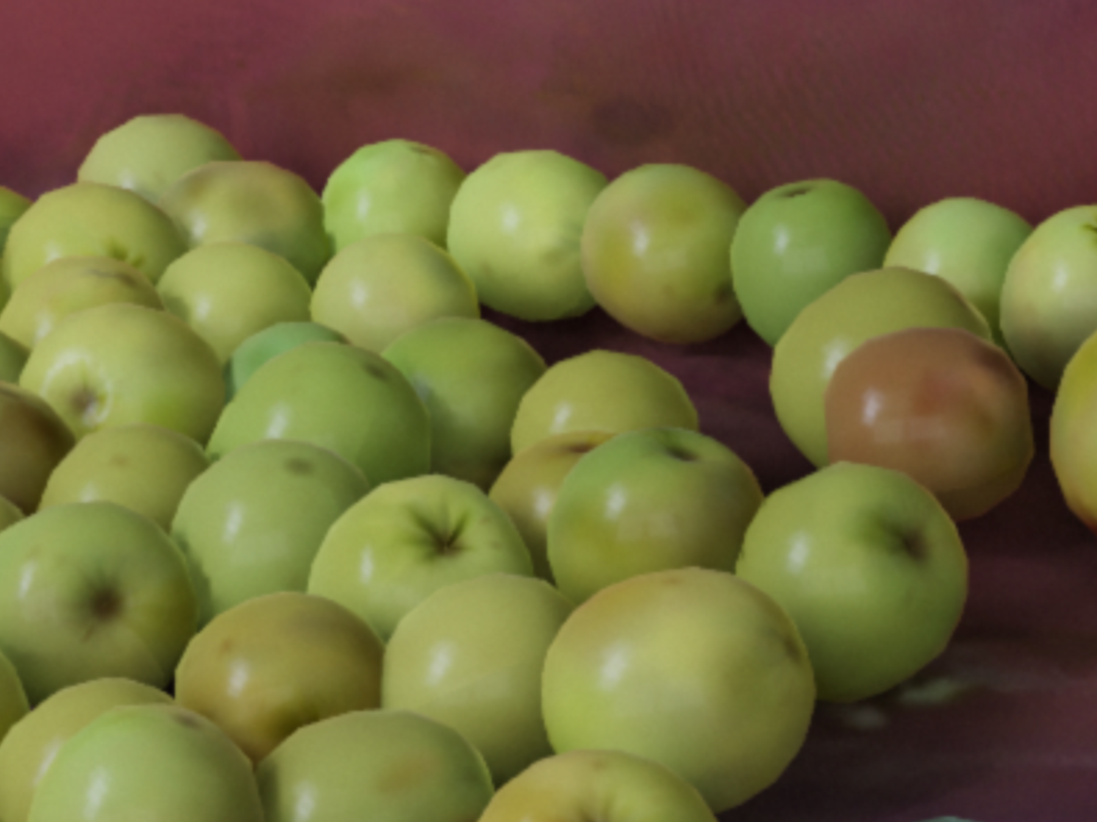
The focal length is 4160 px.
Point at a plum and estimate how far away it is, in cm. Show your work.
Position in the image: (662, 262)
Endpoints: (659, 341), (668, 164)
Span in the image = sqrt((668 - 659)^2 + (341 - 164)^2) = 177 px
Real span ≈ 3.2 cm
Depth = focal length * real span / span in the image = 4160 * 3.2 / 177 = 75.2 cm
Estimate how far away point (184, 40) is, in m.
0.796
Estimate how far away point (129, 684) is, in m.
0.584
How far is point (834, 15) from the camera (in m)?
0.737
